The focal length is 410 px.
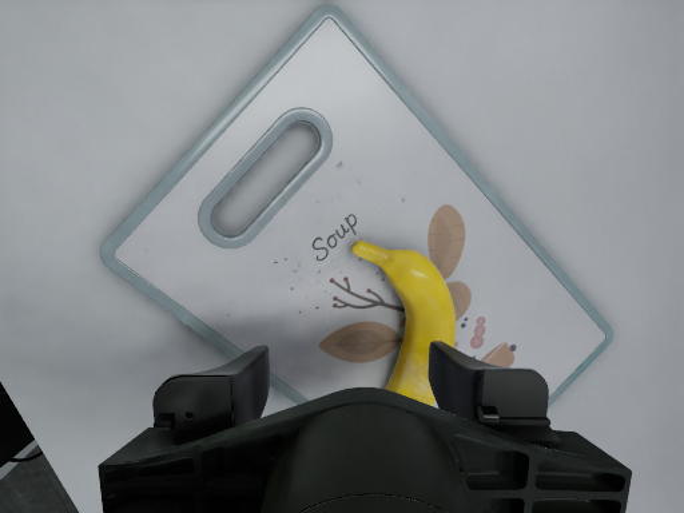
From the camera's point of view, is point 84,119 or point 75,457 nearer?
point 84,119

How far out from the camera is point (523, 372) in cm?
13.8

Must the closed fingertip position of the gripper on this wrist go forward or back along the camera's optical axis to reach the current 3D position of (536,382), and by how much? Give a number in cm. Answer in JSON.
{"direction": "back", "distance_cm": 7.2}

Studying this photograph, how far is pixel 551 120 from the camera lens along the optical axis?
319mm

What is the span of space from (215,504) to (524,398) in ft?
0.347

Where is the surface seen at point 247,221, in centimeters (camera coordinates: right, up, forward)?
(-6.6, 2.5, 28.9)

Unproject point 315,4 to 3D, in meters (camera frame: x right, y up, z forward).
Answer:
(-0.017, 0.163, 0.266)

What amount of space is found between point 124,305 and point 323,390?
0.158 meters

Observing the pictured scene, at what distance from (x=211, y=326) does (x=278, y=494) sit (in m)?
0.209

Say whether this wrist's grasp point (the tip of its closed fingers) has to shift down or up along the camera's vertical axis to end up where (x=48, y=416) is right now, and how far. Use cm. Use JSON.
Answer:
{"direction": "down", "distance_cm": 5.9}

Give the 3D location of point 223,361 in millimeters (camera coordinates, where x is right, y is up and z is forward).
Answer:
(-89, -79, 309)

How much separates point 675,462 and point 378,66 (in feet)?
1.677

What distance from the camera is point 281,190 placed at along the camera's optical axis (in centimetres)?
27.8

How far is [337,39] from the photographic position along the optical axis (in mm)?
263

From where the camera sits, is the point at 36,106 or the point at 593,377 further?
the point at 593,377

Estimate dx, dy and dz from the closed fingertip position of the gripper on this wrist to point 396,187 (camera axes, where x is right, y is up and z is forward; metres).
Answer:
(0.035, 0.104, 0.083)

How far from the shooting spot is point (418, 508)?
3.21 inches

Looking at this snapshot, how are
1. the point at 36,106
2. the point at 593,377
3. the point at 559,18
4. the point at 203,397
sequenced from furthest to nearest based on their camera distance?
1. the point at 593,377
2. the point at 559,18
3. the point at 36,106
4. the point at 203,397

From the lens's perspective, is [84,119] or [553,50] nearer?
[84,119]

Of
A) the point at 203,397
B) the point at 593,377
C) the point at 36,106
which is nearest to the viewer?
the point at 203,397

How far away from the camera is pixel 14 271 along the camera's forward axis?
0.871ft

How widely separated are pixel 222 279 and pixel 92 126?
0.125 m

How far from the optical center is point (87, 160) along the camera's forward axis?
0.851 ft

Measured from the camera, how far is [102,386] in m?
0.294

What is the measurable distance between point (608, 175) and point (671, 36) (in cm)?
11.4

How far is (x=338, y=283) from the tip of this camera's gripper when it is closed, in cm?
9.7

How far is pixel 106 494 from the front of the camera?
0.398 ft
